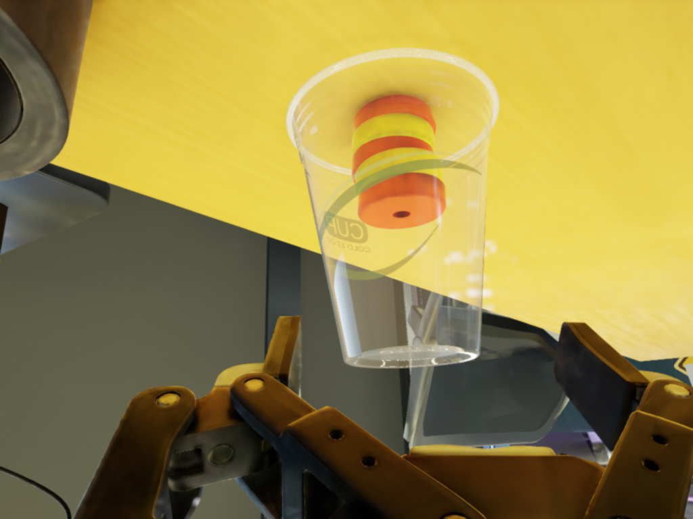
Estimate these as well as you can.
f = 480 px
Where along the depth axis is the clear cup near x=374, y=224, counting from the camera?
17.1 centimetres.
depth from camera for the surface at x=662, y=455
8.6 centimetres.
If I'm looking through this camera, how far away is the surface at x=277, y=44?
17.4 centimetres.
